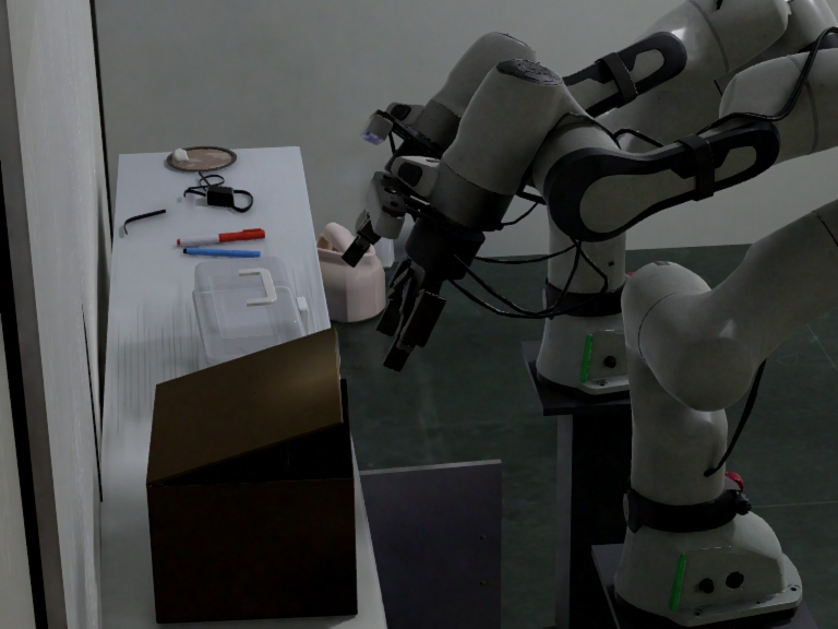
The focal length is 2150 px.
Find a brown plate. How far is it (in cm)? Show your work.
Location: (184, 157)
Edges: (165, 159), (236, 159)
Apparent size = 236 - 165 = 71 px
True size ≈ 13.3 cm
Distance = focal length × true size / apparent size = 2150 × 13.3 / 71 = 402.7 cm
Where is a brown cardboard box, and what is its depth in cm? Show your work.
Location: (307, 534)
Edges: (244, 356), (256, 619)
Apparent size = √((256 - 244)² + (619 - 356)²) = 263 px
True size ≈ 33.6 cm
Distance = focal length × true size / apparent size = 2150 × 33.6 / 263 = 274.7 cm
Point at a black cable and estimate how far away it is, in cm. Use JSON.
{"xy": [224, 194], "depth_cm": 379.0}
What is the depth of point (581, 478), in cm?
316.8
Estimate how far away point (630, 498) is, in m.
2.53
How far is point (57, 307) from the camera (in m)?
2.12
